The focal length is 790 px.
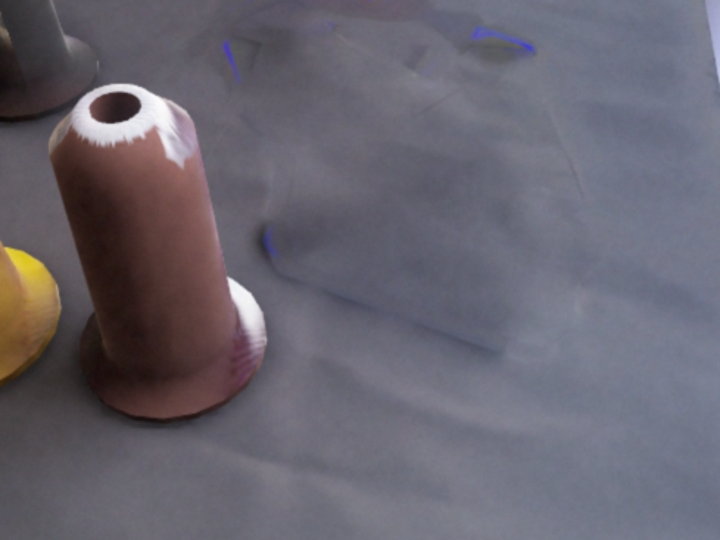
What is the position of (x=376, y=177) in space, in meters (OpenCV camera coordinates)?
(0.008, -0.048, 0.410)

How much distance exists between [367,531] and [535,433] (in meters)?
0.078

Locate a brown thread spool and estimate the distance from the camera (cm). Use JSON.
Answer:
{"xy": [152, 200], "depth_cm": 24.6}

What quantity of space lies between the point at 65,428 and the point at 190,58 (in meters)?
0.251

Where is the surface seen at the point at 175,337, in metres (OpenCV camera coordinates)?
(-0.068, 0.025, 0.293)

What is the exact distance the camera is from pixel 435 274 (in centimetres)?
36.7

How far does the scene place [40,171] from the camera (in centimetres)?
40.6

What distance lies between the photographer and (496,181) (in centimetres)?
41.0

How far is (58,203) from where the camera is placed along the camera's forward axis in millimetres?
391

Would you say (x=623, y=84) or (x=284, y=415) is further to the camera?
(x=623, y=84)

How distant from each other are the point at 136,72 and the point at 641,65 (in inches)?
11.91

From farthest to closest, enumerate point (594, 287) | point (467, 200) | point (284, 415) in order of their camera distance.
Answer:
point (467, 200), point (594, 287), point (284, 415)

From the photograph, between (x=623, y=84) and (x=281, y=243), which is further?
(x=623, y=84)

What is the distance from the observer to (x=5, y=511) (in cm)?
28.8

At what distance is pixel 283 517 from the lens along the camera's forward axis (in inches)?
11.39

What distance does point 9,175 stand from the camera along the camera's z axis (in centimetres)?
40.4

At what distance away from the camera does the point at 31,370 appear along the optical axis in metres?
0.328

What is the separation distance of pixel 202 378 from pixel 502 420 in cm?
12.1
